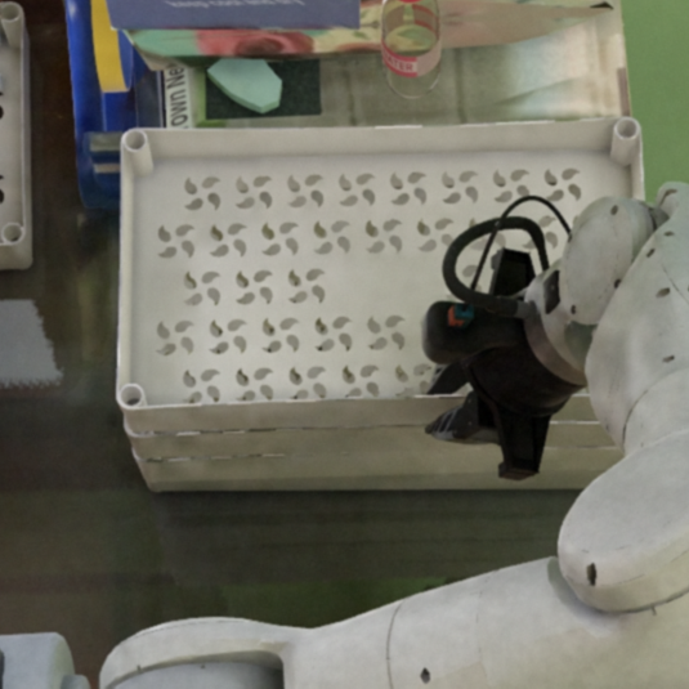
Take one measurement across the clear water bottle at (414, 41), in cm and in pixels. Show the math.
True span ≈ 4.1 cm
Opposite edges: (381, 43), (440, 41)
Apparent span = √((440 - 381)² + (43 - 41)²) = 59 px
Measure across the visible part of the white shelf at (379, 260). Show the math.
True span ≈ 20.8 cm
Opposite edges: (376, 126), (383, 424)
Apparent span = √((383 - 376)² + (424 - 126)²) = 298 px
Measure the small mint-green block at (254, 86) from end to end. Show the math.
True span ≈ 5.0 cm
Opposite edges: (226, 59), (275, 107)
Apparent span = √((275 - 226)² + (107 - 59)²) = 69 px
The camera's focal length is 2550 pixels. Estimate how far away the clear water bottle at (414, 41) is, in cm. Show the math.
Distance from the camera = focal length × true span / apparent span = 2550 × 4.1 / 59 = 177.2 cm
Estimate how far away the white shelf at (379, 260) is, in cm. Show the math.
Distance from the camera = focal length × true span / apparent span = 2550 × 20.8 / 298 = 178.0 cm
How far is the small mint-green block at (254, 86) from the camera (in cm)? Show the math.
Distance from the camera = focal length × true span / apparent span = 2550 × 5.0 / 69 = 184.8 cm
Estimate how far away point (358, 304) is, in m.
1.719
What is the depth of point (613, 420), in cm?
131.5
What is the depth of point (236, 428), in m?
1.691
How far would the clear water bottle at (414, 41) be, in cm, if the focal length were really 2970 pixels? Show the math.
Distance from the camera = focal length × true span / apparent span = 2970 × 4.1 / 59 = 206.4 cm
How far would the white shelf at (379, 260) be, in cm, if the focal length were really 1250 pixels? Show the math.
Distance from the camera = focal length × true span / apparent span = 1250 × 20.8 / 298 = 87.2 cm
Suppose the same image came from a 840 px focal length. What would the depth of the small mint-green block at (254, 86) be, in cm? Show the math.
Distance from the camera = focal length × true span / apparent span = 840 × 5.0 / 69 = 60.9 cm
